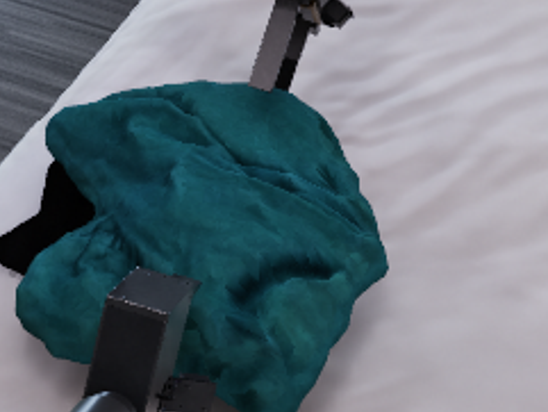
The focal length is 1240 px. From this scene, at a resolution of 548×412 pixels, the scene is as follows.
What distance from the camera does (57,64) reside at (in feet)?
8.205

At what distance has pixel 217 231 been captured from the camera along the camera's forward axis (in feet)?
3.470

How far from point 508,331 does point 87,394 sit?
0.477 m

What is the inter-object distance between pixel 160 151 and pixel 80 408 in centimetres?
40.9

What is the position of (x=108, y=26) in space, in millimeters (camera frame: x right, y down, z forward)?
(-351, -380, 2629)

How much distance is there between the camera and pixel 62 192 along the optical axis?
1212 millimetres

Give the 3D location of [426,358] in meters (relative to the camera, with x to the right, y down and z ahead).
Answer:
(0.134, 0.135, 1.112)

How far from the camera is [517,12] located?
1.565m

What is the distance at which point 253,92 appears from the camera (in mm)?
1223

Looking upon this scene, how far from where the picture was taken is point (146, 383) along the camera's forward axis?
813mm

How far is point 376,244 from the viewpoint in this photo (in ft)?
3.579

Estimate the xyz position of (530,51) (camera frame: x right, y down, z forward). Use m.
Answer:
(0.298, -0.179, 1.501)

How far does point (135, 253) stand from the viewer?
1051 mm

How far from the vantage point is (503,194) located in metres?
1.303
